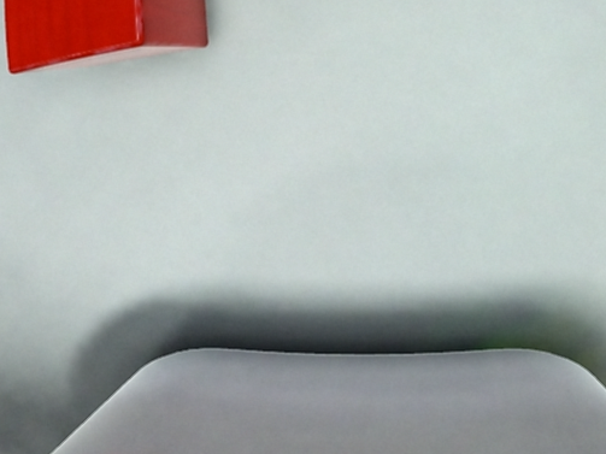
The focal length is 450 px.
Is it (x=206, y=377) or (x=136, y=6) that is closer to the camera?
(x=136, y=6)

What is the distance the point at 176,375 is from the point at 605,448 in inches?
3.68

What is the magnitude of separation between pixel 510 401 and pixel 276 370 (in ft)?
0.175

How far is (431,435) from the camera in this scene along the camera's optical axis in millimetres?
78

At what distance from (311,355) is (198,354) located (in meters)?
0.029

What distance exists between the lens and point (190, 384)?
99 millimetres

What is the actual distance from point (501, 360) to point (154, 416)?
8.0cm

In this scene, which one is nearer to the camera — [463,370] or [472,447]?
[472,447]

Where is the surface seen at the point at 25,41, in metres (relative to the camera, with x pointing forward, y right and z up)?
(0.067, -0.051, 0.030)

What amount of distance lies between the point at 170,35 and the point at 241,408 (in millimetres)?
74

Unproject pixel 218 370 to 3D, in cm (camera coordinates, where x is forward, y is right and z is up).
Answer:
(10.5, -2.1, -3.5)

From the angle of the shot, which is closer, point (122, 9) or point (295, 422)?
point (122, 9)

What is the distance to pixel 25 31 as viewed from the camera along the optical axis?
0.066 metres

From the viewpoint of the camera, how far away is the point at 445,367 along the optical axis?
0.330 ft

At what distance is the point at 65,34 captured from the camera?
6.5 centimetres

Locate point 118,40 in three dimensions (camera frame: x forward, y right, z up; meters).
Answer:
(0.064, -0.030, 0.028)

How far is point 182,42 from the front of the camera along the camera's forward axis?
0.258 feet

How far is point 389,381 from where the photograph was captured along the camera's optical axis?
9.8 centimetres

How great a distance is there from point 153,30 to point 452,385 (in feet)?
0.302

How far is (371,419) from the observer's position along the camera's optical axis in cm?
8.5

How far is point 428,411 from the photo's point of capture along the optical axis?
0.280ft
